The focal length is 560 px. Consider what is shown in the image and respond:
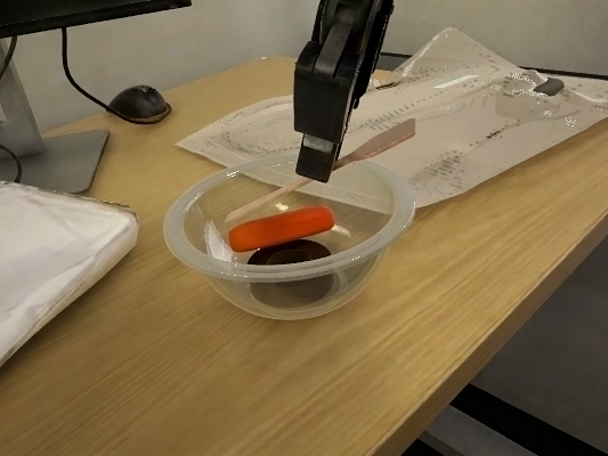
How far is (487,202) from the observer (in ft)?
1.71

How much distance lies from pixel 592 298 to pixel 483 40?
467 millimetres

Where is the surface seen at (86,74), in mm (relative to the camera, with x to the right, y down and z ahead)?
(-366, -258, 929)

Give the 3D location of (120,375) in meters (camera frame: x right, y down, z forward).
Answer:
(-0.124, 0.099, 0.373)

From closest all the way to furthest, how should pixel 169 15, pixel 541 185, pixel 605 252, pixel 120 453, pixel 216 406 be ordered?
pixel 120 453 → pixel 216 406 → pixel 541 185 → pixel 605 252 → pixel 169 15

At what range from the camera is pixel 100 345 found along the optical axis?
1.317ft

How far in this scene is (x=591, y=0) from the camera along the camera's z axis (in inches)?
32.93

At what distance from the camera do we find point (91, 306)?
0.44 m

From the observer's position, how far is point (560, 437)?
3.665 feet

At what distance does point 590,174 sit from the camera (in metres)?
0.54

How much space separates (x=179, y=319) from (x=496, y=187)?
32.3 cm

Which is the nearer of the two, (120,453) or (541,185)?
(120,453)

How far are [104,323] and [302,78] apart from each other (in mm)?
268

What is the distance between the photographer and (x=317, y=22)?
286mm

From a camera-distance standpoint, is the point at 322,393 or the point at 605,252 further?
the point at 605,252

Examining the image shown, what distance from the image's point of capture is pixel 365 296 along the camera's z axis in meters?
0.42

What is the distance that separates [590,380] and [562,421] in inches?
5.17
